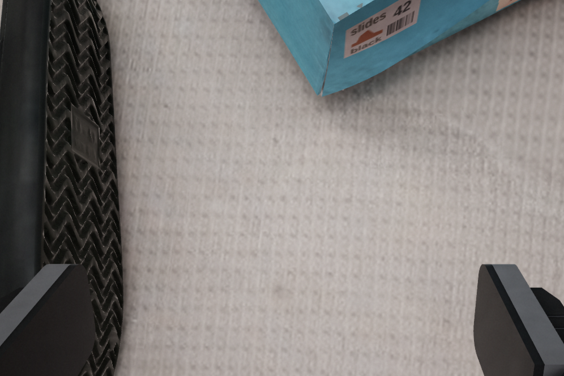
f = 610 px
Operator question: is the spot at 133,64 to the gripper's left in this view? Yes
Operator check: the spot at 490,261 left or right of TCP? right
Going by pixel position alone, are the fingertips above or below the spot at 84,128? Below
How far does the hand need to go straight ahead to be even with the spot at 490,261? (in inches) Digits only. 7.7
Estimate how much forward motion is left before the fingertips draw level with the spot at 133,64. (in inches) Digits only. 10.2
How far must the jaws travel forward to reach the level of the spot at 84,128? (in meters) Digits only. 0.192
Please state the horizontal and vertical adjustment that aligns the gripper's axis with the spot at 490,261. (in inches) 4.1 to the right; 3.8 down
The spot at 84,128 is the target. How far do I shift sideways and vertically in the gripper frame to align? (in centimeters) 12.1 to the left; 1.4 down
